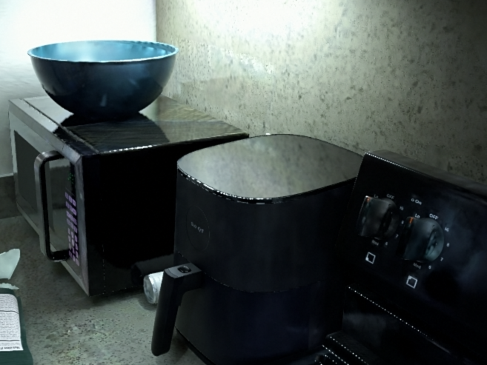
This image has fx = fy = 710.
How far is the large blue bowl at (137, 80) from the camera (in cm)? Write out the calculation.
Actual size ≈ 24.9 cm
Edges: (37, 78), (169, 78)
Size in pixels = 169 - 37 = 132 px
Distance from the camera = focal length * actual size / size in pixels = 710 * 24.9 / 132 = 133.9 cm
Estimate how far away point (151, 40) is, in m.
1.692
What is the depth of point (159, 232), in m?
1.252
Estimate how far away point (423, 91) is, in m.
0.980
